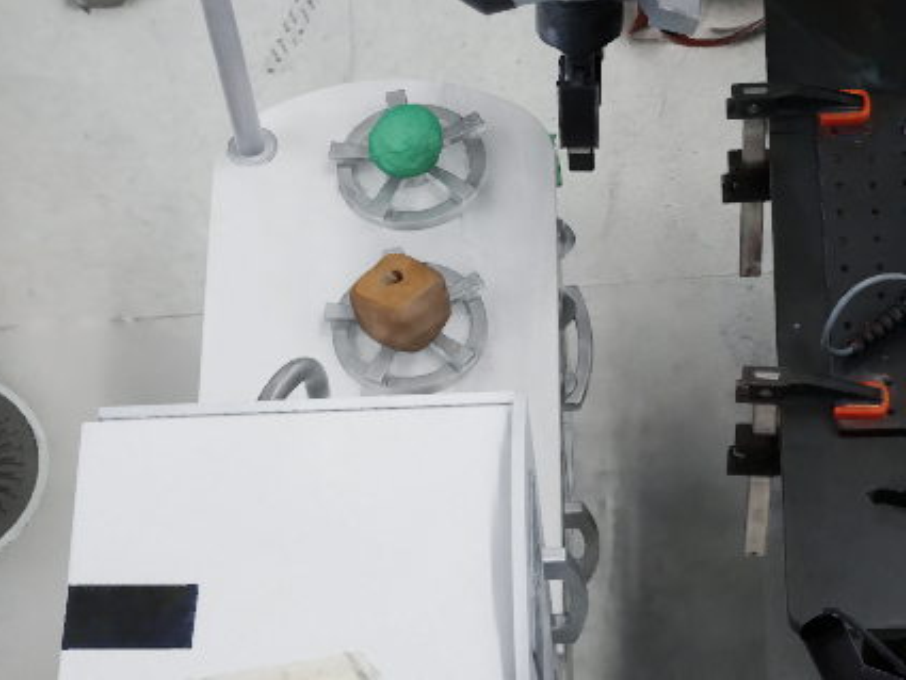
Not the length, the width: how wide is the green ball at (421, 131)?
Options: 0.07 m | 0.11 m | 0.04 m | 0.02 m
0.07 m

Tell me how far into the scene the green ball at (421, 131) sits, measured from the camera.
Options: 5.44 m | 10.96 m | 2.70 m
2.70 m

